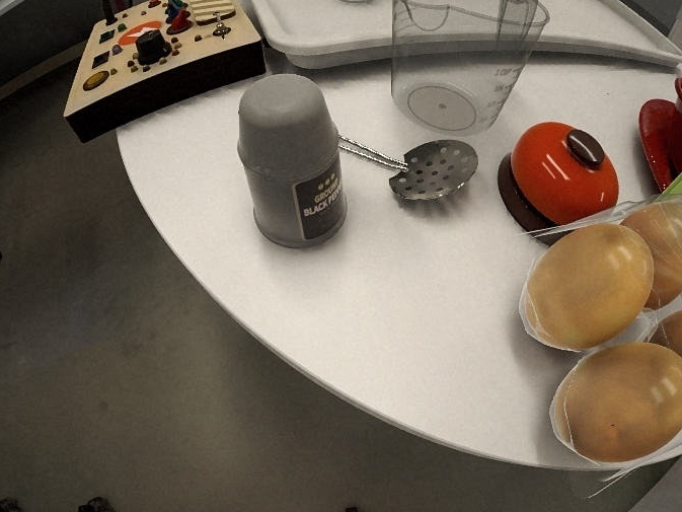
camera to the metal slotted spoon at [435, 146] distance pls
18.0cm
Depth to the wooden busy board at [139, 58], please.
18.7cm
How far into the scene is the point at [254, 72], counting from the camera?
21.7cm
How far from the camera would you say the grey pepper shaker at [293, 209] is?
13.3cm
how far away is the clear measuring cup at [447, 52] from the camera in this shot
13.5cm
